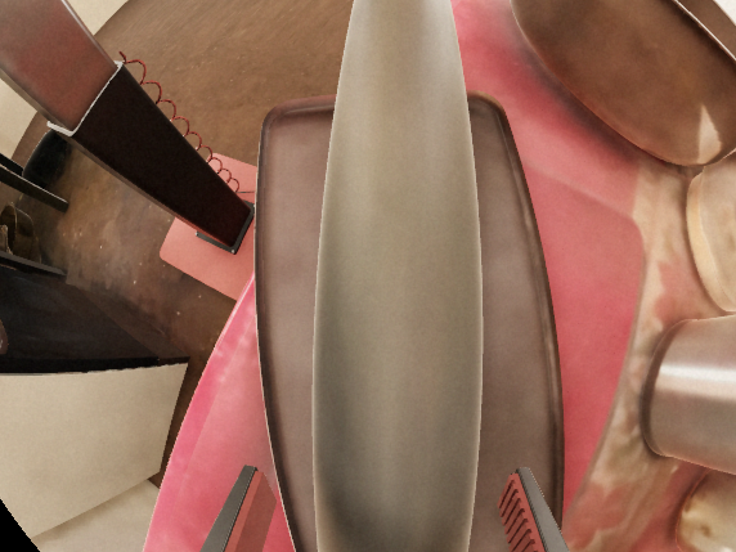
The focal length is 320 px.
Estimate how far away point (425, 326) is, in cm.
11.3
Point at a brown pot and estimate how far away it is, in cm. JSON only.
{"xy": [701, 107], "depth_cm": 16.3}
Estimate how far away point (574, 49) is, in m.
0.22
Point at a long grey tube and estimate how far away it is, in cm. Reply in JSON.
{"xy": [389, 398], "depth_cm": 10.5}
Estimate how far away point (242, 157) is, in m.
1.16
